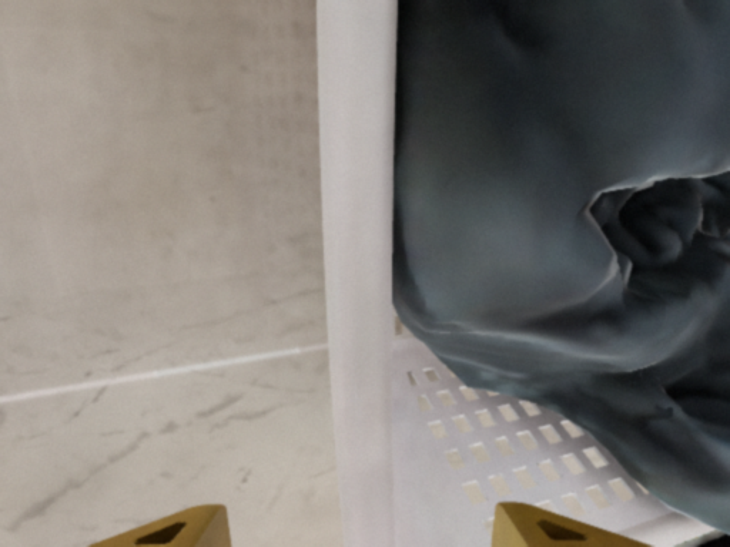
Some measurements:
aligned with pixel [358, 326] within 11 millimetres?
no
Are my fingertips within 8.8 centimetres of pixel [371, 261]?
yes
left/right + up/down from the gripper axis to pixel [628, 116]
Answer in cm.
right: 4.9 centimetres, then up: 6.9 centimetres
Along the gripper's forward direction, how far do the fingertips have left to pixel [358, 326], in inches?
1.0 inches
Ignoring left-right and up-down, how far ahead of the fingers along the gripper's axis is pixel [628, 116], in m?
0.026 metres
